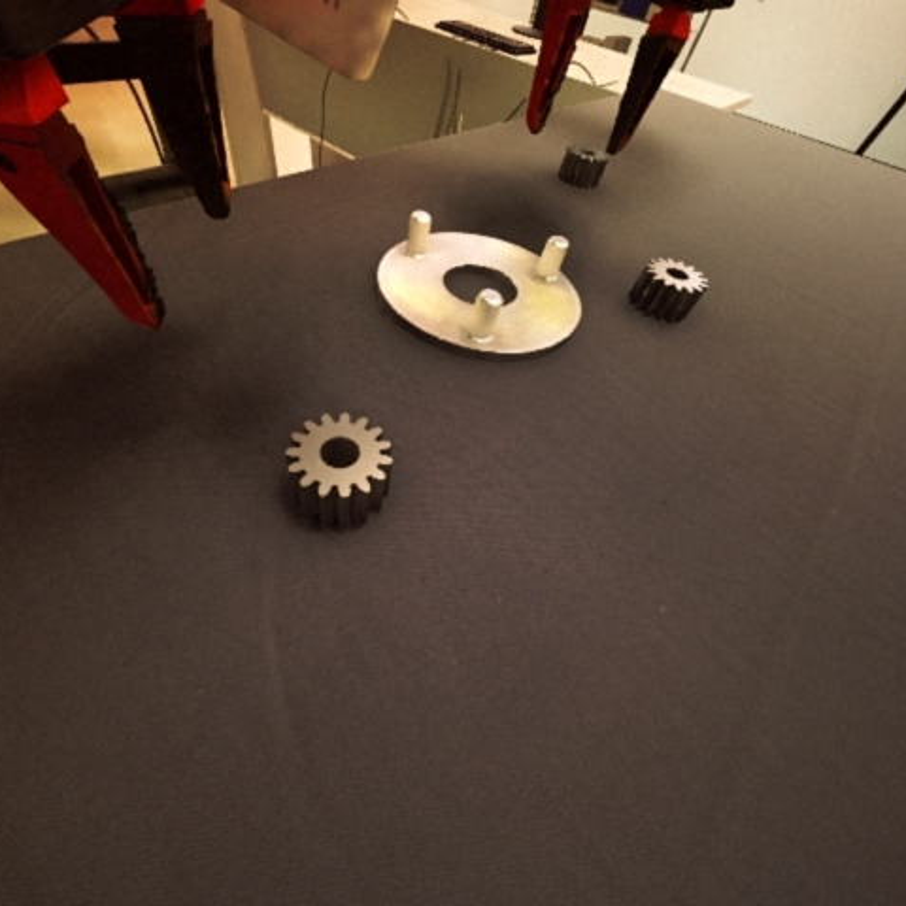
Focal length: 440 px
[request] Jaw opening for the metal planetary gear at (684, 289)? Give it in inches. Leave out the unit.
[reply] 1.6
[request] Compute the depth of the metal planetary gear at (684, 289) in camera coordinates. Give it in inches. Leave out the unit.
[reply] 11.4
